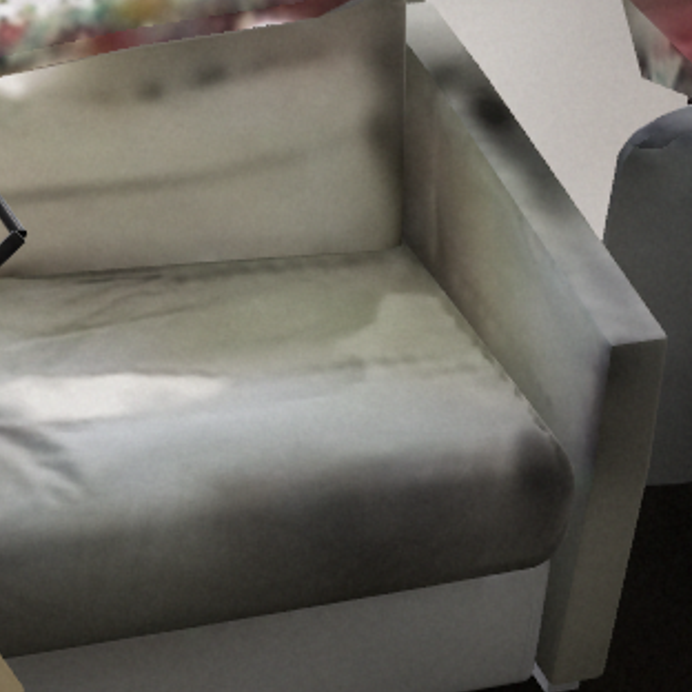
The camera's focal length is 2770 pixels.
1. Report the depth value at the point at (154, 653). Answer in m. A rough figure will do.
3.6 metres
2. Camera-to-point at (564, 242) range, in m? A rough figure will do.
3.7 metres
3. Looking at this photo, what's the depth of the point at (327, 7), in m? A rough figure will do.
3.7 metres
4. Does the point at (533, 644) fall at a range of less than 8.5 metres from the camera?
Yes
5. Report the depth value at the point at (471, 211). Answer in m. A rough figure will do.
3.9 metres
6. Could you estimate how far the point at (617, 482) is from the camera, in m? A rough figure will do.
3.7 metres
7. Distance of the point at (548, 375) from the lens, in m? A rough figure will do.
3.7 metres
8. What is the Euclidean distance between the point at (471, 211) and the point at (327, 7), in m? A rough figure will do.
0.4 metres
